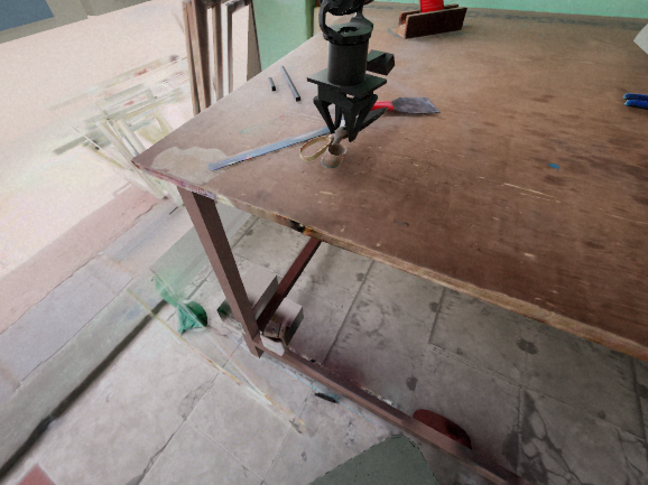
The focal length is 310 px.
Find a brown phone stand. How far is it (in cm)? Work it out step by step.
Location: (452, 20)
Edges: (398, 26), (465, 16)
Apparent size = √((465 - 398)² + (26 - 16)²) = 68 px
Actual size ≈ 20.1 cm
Distance from the camera = focal length · actual size / apparent size = 310 · 20.1 / 68 = 91.6 cm
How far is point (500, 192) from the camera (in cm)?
44.8
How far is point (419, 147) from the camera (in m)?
0.540
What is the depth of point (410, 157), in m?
0.521
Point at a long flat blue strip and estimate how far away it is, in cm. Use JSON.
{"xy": [299, 137], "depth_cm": 58.3}
